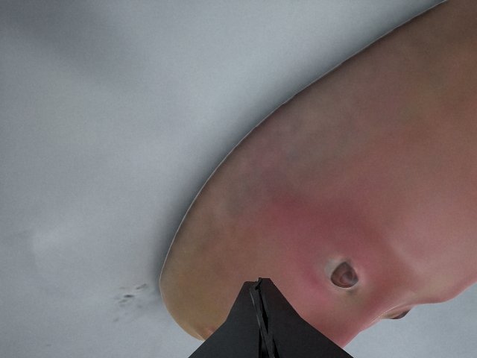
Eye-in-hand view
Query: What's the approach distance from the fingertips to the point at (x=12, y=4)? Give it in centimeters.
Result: The point at (x=12, y=4) is 2.4 centimeters ahead.
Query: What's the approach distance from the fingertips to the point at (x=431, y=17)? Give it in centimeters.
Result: The point at (x=431, y=17) is 6.1 centimeters ahead.
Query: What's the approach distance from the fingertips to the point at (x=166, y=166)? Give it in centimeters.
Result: The point at (x=166, y=166) is 6.3 centimeters ahead.
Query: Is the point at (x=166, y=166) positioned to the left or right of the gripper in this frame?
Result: For the point at (x=166, y=166), it's left.
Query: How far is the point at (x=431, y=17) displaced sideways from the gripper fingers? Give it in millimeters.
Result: From here, 57 millimeters to the right.
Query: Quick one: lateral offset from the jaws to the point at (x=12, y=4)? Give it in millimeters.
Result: 66 millimeters to the left.
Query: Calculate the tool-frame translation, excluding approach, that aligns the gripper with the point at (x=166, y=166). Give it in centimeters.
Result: Move the gripper 3.3 centimeters to the left and 1.4 centimeters up.
